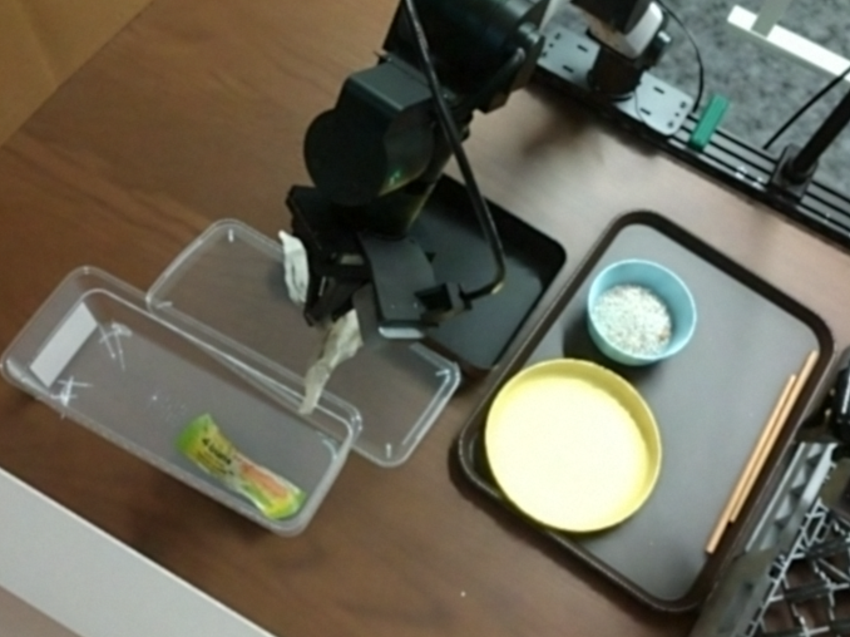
- Could a parallel gripper set to 0.08 metres close around the yellow plate seen at [578, 445]? Write 1 for yes and 0 for no.
= 0
- How wide is the light blue bowl seen at [678, 334], in metres?
= 0.122
- Work out whether the light blue bowl seen at [678, 334] or the crumpled napkin seen at [326, 355] is the more distant one.
= light blue bowl
- How far off is the yellow plate seen at [578, 445] from whoever took this picture, in metres?
= 0.910
